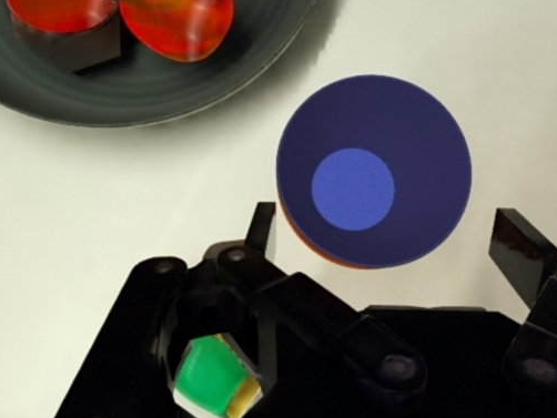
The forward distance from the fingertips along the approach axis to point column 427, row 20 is 138 mm.
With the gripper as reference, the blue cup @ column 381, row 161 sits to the right.
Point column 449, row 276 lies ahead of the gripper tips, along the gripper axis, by 56 mm.
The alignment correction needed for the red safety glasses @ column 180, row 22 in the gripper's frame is 104 mm left and 76 mm up.
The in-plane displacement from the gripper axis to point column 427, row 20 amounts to 49 mm right and 77 mm up.
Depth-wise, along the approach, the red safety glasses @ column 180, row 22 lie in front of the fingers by 91 mm.
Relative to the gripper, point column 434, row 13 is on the right.
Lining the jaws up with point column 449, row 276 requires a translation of 54 mm right and 71 mm down.
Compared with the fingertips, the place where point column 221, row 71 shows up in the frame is higher.
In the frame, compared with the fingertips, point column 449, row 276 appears lower.
